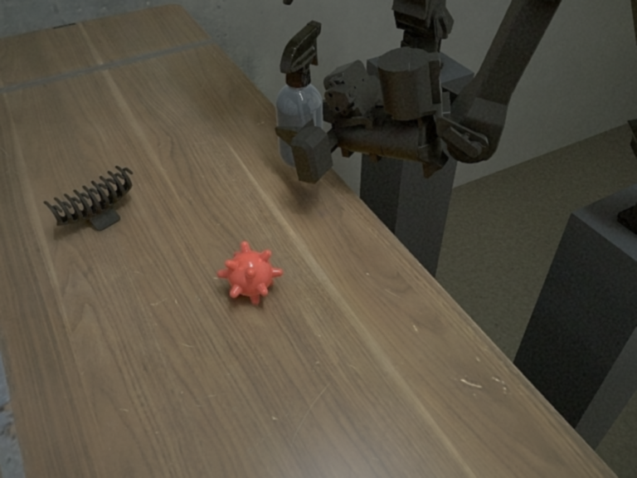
How far from the camera would you say the black hair clip located at <96, 216> is in inches? Round it. 29 inches
Camera distance of the red spiky ball located at <252, 273> in inches? Round it. 24 inches
Is it the case that pixel <542, 221> is closer to the camera than pixel <276, 193>? nope
From the camera's point of view, is pixel <333, 184> or pixel <2, 411> farther away? pixel <333, 184>
Estimate how far from the lens pixel <504, 1> is. Measure in inches. Round it. 68 inches
how far away is pixel <273, 45> from the camera in this shot
Measure in inches. Round it. 57 inches
Is pixel <221, 304> less than 30 inches from the camera? yep
